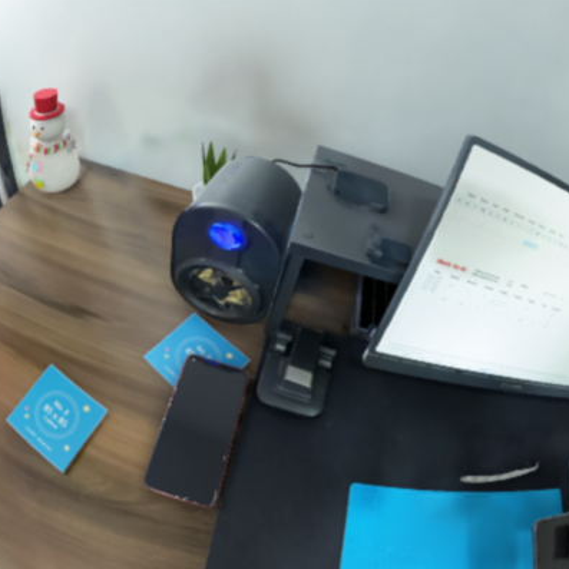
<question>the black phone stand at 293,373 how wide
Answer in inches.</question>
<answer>3.0 in</answer>
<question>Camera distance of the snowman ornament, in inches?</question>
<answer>18.3 in</answer>
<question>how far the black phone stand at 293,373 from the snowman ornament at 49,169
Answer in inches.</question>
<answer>19.2 in</answer>
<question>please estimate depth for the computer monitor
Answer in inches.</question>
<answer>13.3 in</answer>
